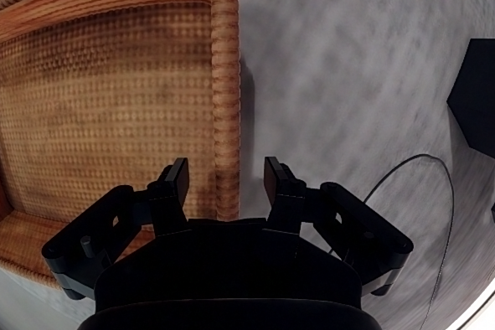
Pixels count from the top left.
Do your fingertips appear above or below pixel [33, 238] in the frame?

Above

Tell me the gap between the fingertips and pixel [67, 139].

8.5in

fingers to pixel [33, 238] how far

12.2in

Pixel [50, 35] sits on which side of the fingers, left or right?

Left

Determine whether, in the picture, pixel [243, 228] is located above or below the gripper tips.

Below

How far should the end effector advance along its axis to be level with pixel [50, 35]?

3.6in

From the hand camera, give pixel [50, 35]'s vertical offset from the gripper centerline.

Up 4.9in

